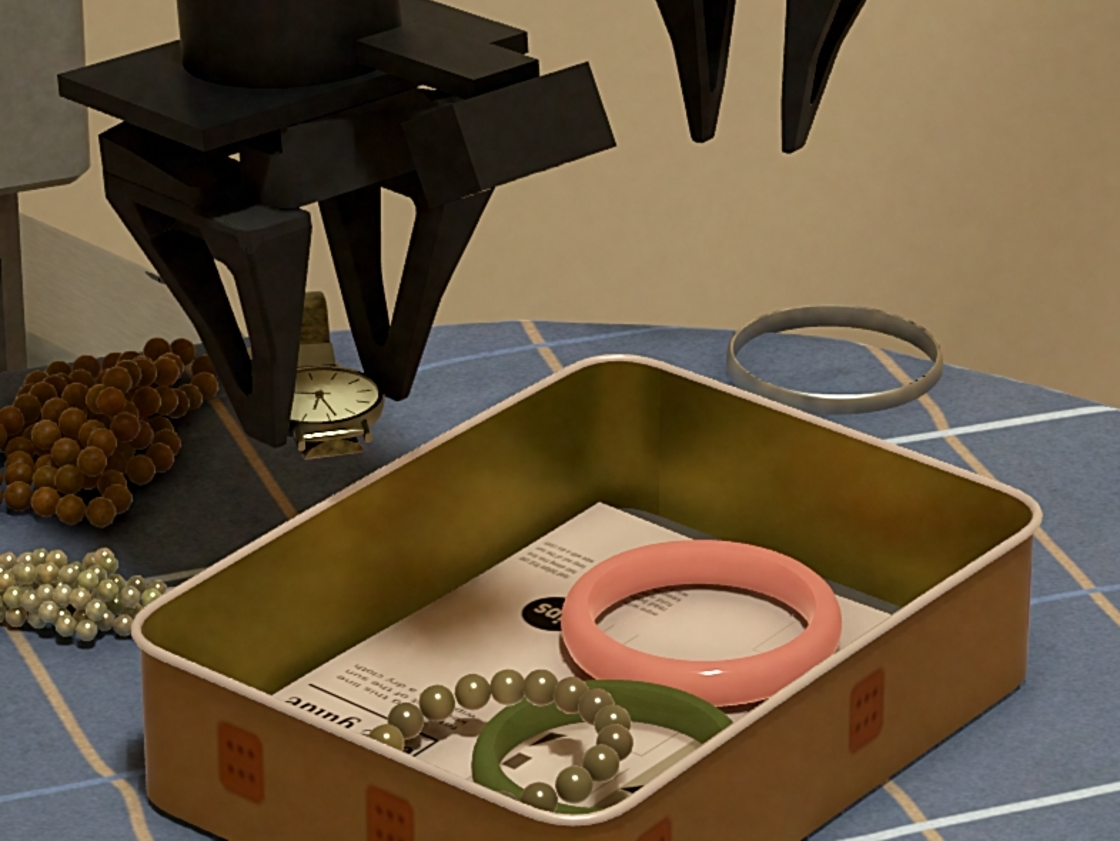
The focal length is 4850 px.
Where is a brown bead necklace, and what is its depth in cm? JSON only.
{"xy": [34, 427], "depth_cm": 138.6}
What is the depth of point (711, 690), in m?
1.268
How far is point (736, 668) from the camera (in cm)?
126.9
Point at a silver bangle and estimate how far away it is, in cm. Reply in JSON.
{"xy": [905, 329], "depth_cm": 148.0}
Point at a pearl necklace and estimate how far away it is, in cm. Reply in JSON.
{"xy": [53, 593], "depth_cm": 131.2}
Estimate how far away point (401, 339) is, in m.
1.282
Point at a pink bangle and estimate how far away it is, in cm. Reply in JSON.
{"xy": [578, 621], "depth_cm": 129.0}
